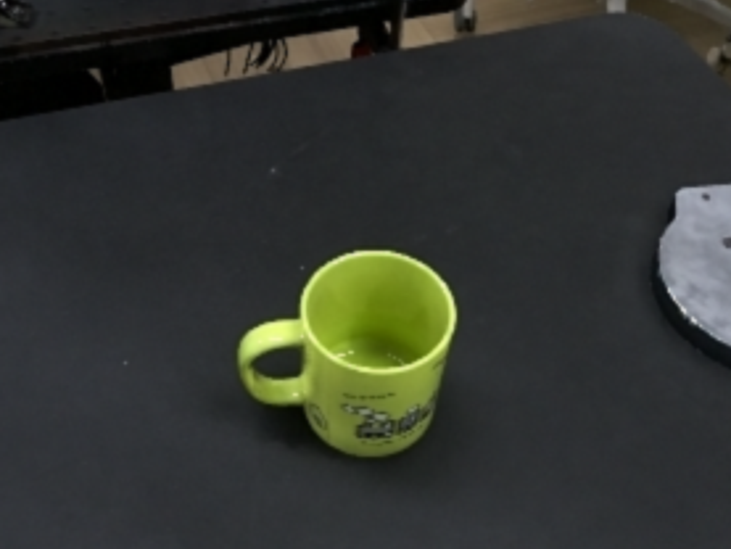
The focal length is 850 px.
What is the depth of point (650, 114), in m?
0.751
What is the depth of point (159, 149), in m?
0.677
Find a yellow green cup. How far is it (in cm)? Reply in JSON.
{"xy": [383, 352], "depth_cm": 55.8}
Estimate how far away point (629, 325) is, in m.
0.597
